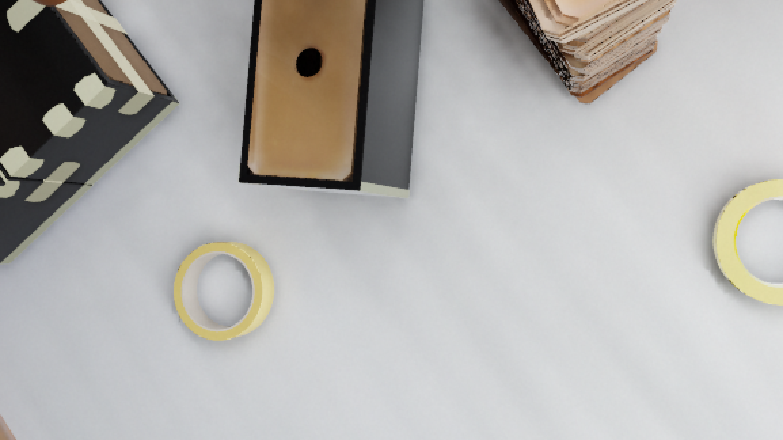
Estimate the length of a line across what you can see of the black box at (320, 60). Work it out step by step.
Physical span ≈ 16.5 cm
Opposite edges: (249, 55), (419, 69)
Span in pixels = √((419 - 249)² + (69 - 55)²) = 171 px
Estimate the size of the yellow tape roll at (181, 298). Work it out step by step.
Physical span ≈ 10.2 cm
Opposite edges: (174, 291), (274, 291)
Span in pixels = 274 - 174 = 100 px
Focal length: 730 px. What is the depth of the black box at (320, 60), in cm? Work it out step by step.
Distance = focal length · physical span / span in pixels = 730 · 16.5 / 171 = 70.4 cm
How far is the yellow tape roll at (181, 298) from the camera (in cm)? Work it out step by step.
Distance = focal length · physical span / span in pixels = 730 · 10.2 / 100 = 74.5 cm
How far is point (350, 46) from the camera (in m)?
0.602
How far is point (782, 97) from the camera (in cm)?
66.7
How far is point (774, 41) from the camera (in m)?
0.670
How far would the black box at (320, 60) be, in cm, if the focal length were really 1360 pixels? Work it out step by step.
Distance = focal length · physical span / span in pixels = 1360 · 16.5 / 171 = 131.2 cm
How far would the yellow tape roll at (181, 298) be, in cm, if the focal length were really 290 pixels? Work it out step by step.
Distance = focal length · physical span / span in pixels = 290 · 10.2 / 100 = 29.6 cm
